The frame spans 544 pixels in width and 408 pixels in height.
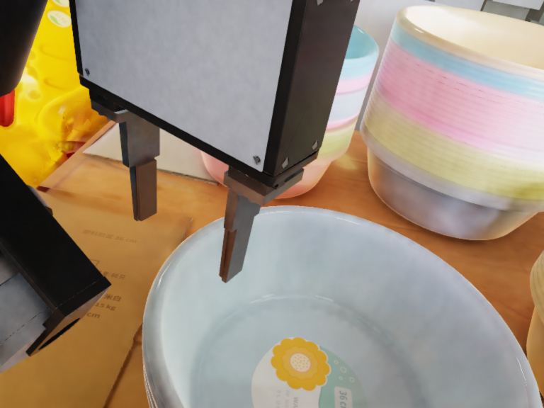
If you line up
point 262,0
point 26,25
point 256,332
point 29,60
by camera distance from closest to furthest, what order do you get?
point 262,0 < point 26,25 < point 256,332 < point 29,60

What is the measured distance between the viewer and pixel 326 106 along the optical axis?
19.0cm

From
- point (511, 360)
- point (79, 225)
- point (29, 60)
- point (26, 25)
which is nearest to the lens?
point (26, 25)

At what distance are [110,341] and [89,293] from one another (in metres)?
0.292

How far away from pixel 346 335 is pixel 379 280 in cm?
8.3

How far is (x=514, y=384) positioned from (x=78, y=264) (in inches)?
15.07

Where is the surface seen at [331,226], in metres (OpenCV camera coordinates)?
(0.078, 0.029, 0.530)

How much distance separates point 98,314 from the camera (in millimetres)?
514

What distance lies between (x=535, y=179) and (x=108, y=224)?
2.241 ft

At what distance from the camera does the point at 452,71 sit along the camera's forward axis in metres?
0.604

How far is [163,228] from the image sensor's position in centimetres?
66.8

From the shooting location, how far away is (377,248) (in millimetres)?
526

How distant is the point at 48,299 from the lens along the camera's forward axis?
0.219 meters

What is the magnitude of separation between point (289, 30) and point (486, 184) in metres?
0.609

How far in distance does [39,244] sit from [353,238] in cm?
38.6

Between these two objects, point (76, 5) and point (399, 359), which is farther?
point (399, 359)

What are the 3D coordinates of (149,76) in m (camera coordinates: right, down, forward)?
(-0.060, -0.063, 0.199)

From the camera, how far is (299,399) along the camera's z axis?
441 mm

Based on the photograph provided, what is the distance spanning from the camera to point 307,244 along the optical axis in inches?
21.17

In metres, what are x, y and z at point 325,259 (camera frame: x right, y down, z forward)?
(0.072, 0.075, 0.546)

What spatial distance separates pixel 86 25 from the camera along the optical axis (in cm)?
21.1

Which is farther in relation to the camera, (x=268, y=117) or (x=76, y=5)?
(x=76, y=5)
